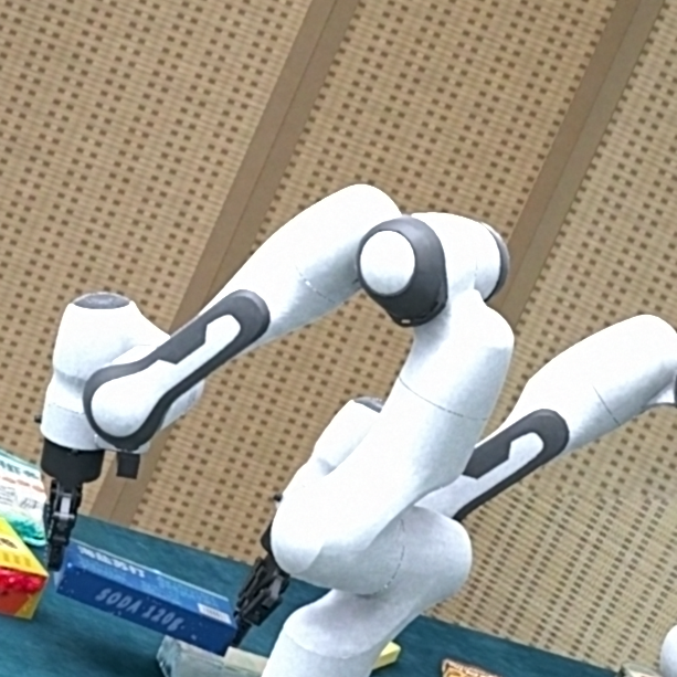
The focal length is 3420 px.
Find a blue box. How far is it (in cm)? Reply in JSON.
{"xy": [117, 592], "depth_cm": 411.1}
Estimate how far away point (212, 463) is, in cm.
540.9
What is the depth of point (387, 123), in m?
5.237
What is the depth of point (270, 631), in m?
4.560
